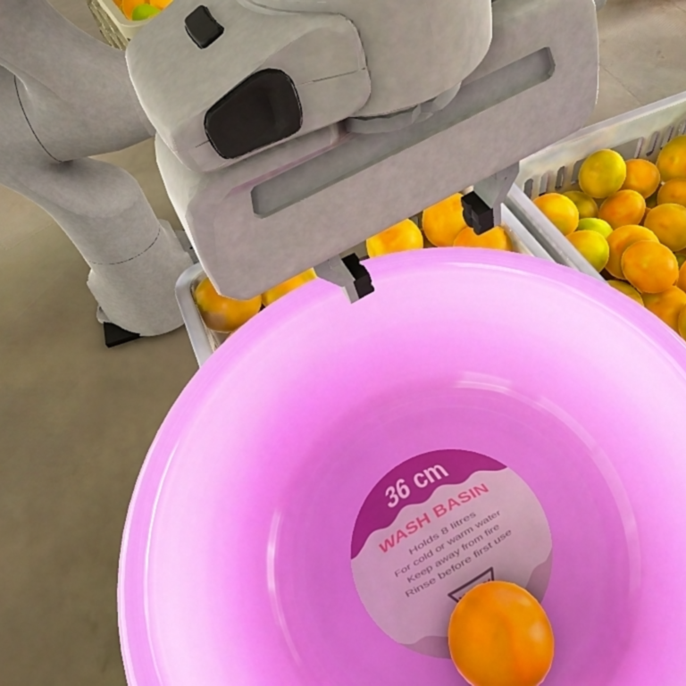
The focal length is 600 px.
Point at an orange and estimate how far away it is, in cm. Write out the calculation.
Pixel: (519, 637)
Edges: (448, 633), (552, 633)
Size in the image = 552 - 448 = 104 px
Actual size ~ 6.2 cm
Depth = focal length * actual size / size in the image = 600 * 6.2 / 104 = 35.8 cm
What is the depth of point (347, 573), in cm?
42.2
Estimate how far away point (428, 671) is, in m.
0.387
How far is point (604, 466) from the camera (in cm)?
43.2
